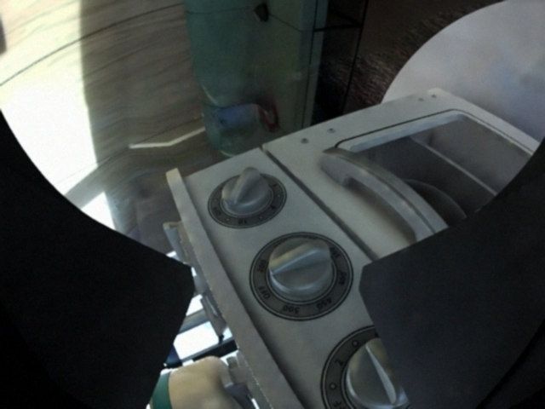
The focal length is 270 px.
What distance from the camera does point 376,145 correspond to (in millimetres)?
246

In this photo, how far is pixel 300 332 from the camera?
12.6 centimetres

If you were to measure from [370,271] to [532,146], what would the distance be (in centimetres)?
30.8

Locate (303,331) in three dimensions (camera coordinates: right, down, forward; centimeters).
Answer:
(1.5, 6.3, 12.6)

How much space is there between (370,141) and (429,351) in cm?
21.7

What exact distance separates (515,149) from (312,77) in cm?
136.8

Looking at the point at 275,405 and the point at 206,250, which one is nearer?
the point at 275,405

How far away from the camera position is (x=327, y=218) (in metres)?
0.178

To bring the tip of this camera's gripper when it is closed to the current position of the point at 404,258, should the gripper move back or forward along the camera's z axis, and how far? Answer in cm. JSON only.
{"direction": "back", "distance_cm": 3.5}

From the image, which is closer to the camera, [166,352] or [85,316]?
[85,316]

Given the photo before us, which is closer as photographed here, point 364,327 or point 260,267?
point 364,327

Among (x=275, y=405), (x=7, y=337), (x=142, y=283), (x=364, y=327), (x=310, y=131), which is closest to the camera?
(x=7, y=337)

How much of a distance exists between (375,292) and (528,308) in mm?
61

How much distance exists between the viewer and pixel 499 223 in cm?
3.4

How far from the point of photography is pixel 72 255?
0.037 metres

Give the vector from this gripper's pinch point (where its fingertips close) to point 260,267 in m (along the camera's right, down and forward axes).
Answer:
(-0.009, 0.008, 0.054)

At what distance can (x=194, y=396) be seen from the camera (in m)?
0.151

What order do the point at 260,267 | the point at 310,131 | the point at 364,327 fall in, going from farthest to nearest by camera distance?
the point at 310,131, the point at 260,267, the point at 364,327

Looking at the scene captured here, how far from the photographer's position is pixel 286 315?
0.133m

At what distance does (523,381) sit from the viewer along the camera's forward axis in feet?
0.077

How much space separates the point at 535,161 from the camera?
2.7 cm

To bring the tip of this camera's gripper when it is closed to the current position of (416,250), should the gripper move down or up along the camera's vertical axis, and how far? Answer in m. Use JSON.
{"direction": "up", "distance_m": 0.017}

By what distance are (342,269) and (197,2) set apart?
1.723 m

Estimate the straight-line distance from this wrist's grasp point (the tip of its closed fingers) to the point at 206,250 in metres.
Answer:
0.074

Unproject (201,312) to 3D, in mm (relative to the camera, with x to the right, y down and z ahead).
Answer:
(-112, 170, 400)

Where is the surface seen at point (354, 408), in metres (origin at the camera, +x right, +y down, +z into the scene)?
(0.036, 0.091, 0.094)

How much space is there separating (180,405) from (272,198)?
0.540 ft
